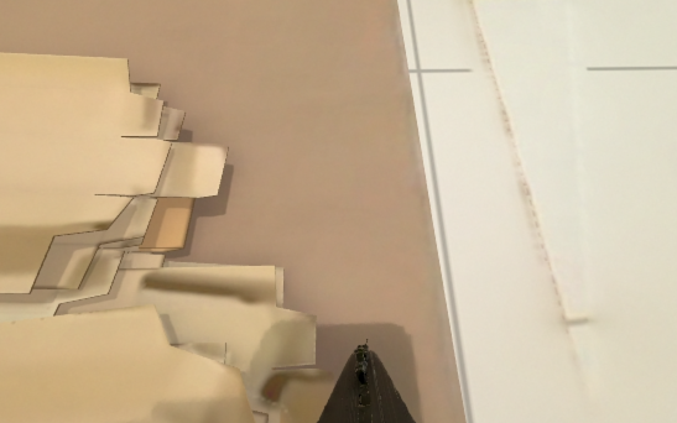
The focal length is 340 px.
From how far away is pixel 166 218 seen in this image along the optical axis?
109 mm

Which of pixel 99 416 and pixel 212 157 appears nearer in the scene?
pixel 99 416

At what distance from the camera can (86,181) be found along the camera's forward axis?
0.339ft

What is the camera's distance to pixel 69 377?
0.262 ft

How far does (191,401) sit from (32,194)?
0.244 ft

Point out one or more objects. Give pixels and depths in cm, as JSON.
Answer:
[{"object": "cardboard blank", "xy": [57, 140], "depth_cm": 11.0}]

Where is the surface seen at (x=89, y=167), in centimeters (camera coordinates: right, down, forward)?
(-7.3, -1.3, 10.5)

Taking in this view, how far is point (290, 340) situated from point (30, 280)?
0.06 m

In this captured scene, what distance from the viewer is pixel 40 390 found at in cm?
7.9

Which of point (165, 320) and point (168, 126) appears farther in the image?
point (168, 126)

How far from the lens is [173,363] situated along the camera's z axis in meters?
0.08

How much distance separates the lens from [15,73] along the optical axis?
0.12 m

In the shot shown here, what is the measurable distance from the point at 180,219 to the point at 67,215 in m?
0.03

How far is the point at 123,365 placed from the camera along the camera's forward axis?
0.264 feet

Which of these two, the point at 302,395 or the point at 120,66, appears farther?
the point at 120,66

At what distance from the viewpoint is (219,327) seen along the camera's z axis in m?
0.09

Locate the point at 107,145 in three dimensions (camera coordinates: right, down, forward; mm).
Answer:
(-71, -21, 109)

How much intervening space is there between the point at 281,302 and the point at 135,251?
4.6cm
